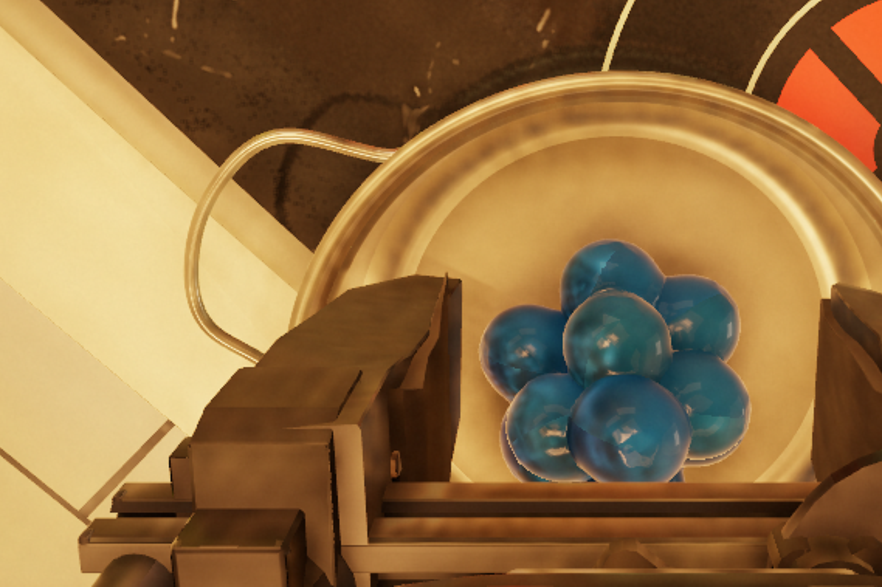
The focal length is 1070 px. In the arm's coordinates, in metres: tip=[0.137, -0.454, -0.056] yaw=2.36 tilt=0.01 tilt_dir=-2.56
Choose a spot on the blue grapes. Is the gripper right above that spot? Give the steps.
Blue grapes: pixel (645, 414)
Spot straight below the gripper: (627, 322)
Gap right in the picture: about 0.003 m
Gap up in the picture: about -0.010 m
Picture right, in the arm's axes = (cos(yaw), sin(yaw)) = (cos(2.36), sin(2.36)) = (-0.710, 0.704)
Picture up, in the arm's axes = (-sin(yaw), cos(yaw)) = (-0.704, -0.710)
Move = gap right * picture right + gap up * picture up = 0.003 * (-0.710, 0.704) + (-0.010) * (-0.704, -0.710) = (0.005, 0.009) m
Goal = tip + move = (0.137, -0.454) + (0.005, 0.009) = (0.142, -0.445) m
Length of the move = sqrt(0.005^2 + 0.009^2) = 0.010 m
Lined up (within 0.02 m)? 0.010 < 0.02, so yes
